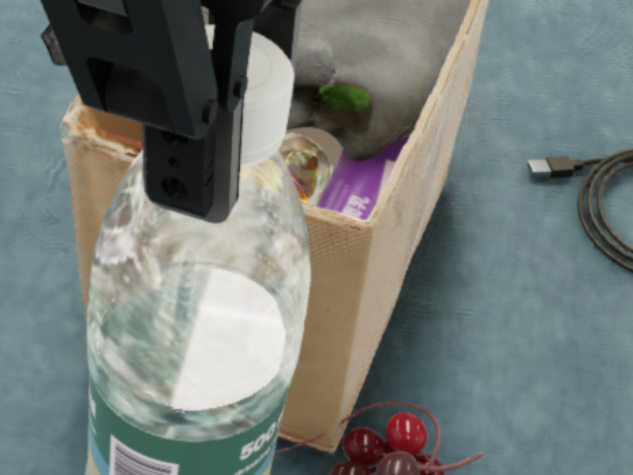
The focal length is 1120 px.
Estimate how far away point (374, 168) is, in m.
0.533
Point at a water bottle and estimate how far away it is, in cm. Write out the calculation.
Position in the image: (187, 466)
Edges: (89, 365), (291, 379)
Span in the image = √((291 − 89)² + (379 − 365)²) = 202 px
True span ≈ 5.9 cm
Depth = focal length × true span / span in the image = 1120 × 5.9 / 202 = 32.7 cm
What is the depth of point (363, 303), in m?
0.474
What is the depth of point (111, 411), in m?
0.335
